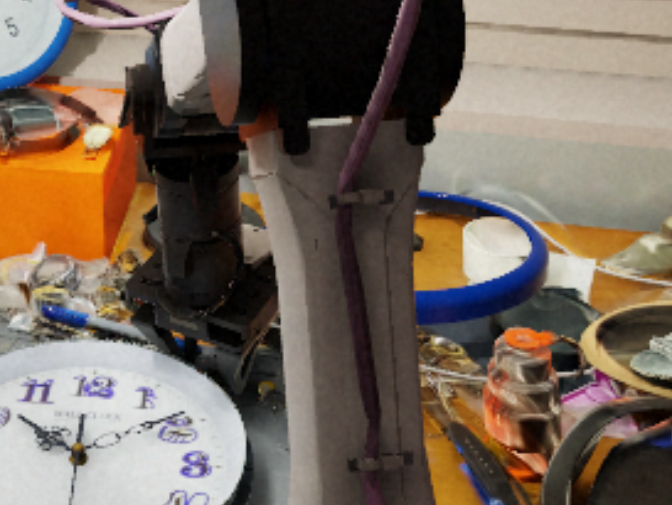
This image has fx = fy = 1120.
camera depth of the surface at (643, 501) (inches): 29.5
the surface at (427, 84) to the surface at (587, 144) dist (inches): 26.7
the surface at (643, 501) to the surface at (550, 33) straight line (inches): 22.1
sensor-to-surface at (660, 353) distance (inches): 34.3
